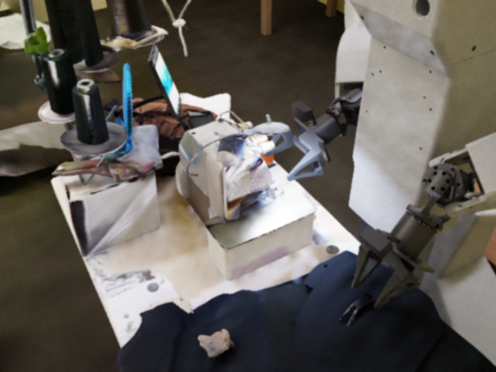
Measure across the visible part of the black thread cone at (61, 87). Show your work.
Physical size: about 11.5 cm
Edges: (54, 49), (67, 113)
Apparent size = sqrt((67 - 54)^2 + (113 - 49)^2) = 65 px
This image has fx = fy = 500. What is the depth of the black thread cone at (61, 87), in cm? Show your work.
Distance = focal length * physical size / apparent size = 500 * 11.5 / 65 = 88.5 cm
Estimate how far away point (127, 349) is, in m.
0.84
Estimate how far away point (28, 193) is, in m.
2.32
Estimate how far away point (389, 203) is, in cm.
96.8
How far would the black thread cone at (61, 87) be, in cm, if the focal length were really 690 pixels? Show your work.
Distance = focal length * physical size / apparent size = 690 * 11.5 / 65 = 122.1 cm
